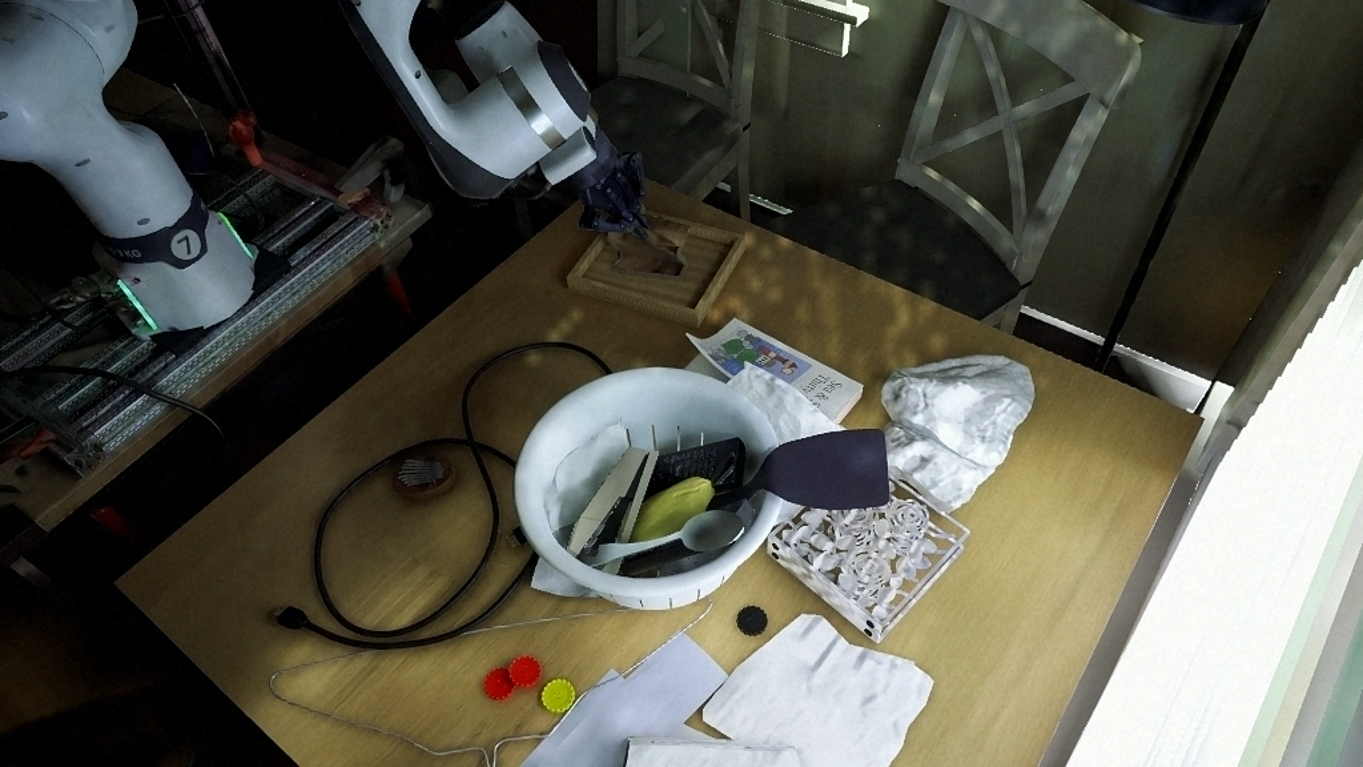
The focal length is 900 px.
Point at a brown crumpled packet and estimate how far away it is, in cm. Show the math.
Position in the image: (640, 258)
Edges: (643, 276), (651, 215)
Size in pixels = √((651 - 643)² + (276 - 215)²) = 62 px
Physical size ≈ 8.7 cm
Depth = focal length × physical size / size in pixels = 900 × 8.7 / 62 = 126.3 cm
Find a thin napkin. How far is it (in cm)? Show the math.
Position in the image: (815, 685)
Edges: (744, 661), (903, 740)
Size in pixels = √((903 - 744)² + (740 - 661)²) = 178 px
Physical size ≈ 16.6 cm
Depth = focal length × physical size / size in pixels = 900 × 16.6 / 178 = 83.9 cm
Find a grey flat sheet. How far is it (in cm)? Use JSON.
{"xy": [679, 670], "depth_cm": 90.5}
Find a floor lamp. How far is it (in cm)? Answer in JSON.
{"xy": [1169, 8], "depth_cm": 72.7}
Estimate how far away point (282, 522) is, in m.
1.047
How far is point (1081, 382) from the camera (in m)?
1.112
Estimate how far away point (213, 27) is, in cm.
203.1
